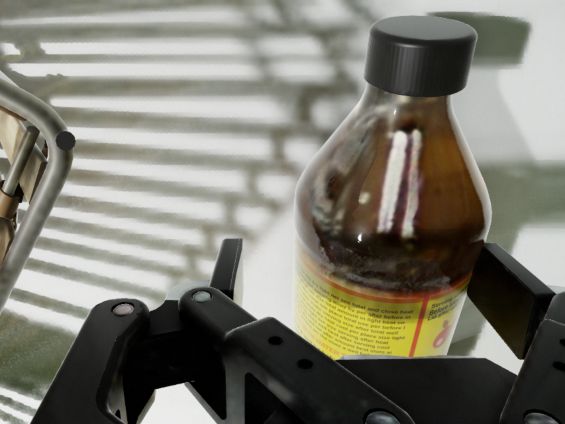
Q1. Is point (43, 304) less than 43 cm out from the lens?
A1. Yes

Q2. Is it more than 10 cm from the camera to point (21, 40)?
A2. Yes

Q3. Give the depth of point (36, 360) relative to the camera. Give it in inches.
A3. ~10.3 in

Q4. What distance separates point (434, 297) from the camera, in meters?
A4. ~0.153 m

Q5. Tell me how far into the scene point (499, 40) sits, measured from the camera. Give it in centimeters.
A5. ~17.4 cm

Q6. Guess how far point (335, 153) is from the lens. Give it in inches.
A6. ~6.0 in

